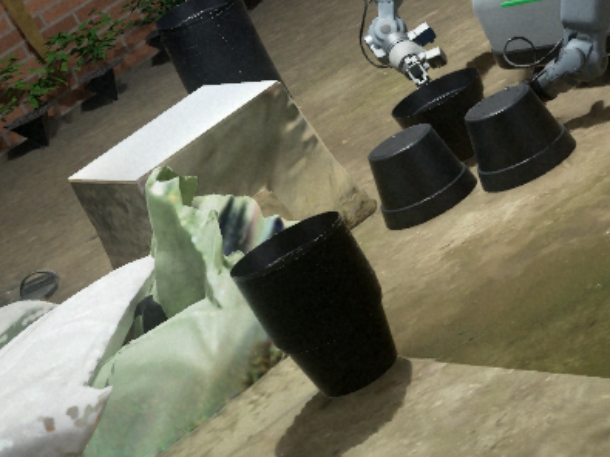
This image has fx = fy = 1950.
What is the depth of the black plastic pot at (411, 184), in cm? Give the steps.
Physical size ≈ 18.5 cm
Edges: (378, 194), (455, 155)
Size in pixels = √((455 − 378)² + (194 − 155)²) = 86 px
Depth = focal length × physical size ÷ size in pixels = 1950 × 18.5 ÷ 86 = 419.5 cm
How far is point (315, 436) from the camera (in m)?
3.360
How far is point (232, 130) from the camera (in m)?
4.235
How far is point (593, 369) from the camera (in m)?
3.059
